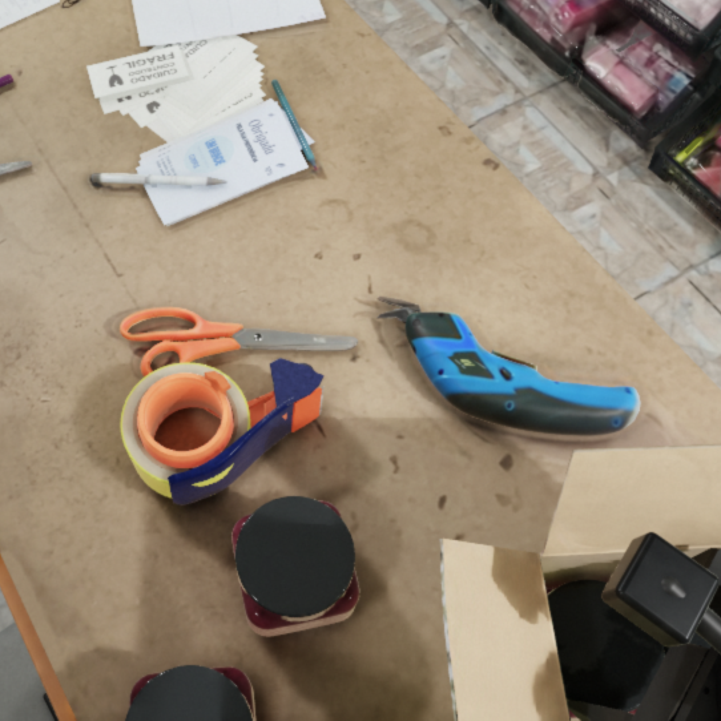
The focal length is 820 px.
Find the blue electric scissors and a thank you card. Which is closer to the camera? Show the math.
Blue electric scissors: pixel (478, 386), depth: about 66.9 cm
Thank you card: pixel (246, 140), depth: about 83.3 cm
Depths: 66.9 < 83.3
Closer to the camera: blue electric scissors
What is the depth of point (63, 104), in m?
0.87
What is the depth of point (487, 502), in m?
0.66
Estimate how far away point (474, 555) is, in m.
0.47
